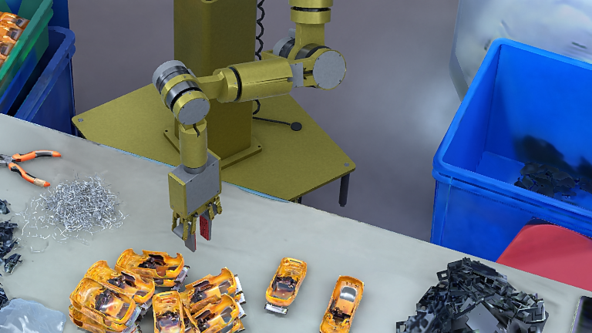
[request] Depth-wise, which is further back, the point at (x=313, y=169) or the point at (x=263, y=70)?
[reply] The point at (x=313, y=169)
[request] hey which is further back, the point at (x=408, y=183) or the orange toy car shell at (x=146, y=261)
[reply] The point at (x=408, y=183)
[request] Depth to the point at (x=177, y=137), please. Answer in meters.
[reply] 3.89 m
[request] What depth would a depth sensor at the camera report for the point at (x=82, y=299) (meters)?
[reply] 2.97 m
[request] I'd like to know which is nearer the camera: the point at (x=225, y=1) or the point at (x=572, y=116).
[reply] The point at (x=225, y=1)
